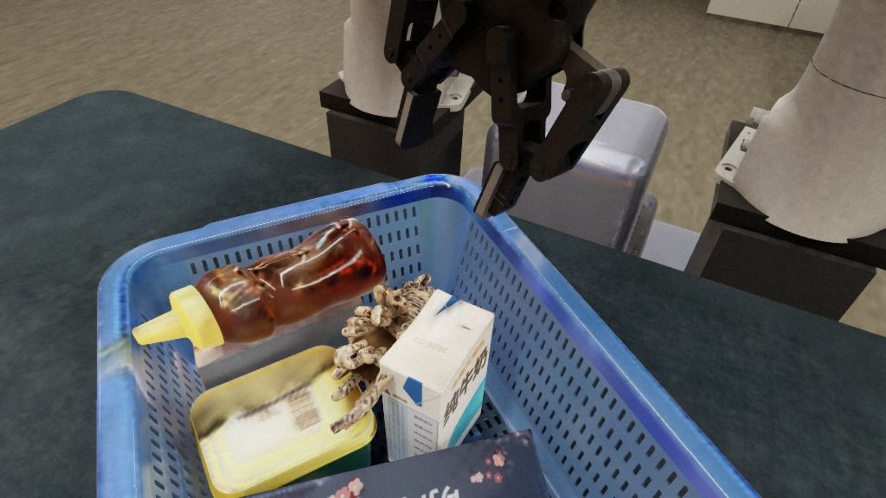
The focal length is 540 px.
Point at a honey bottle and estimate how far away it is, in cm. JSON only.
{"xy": [253, 309], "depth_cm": 30.6}
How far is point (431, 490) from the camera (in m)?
0.285
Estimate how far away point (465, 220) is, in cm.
41.5
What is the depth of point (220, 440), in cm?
30.1
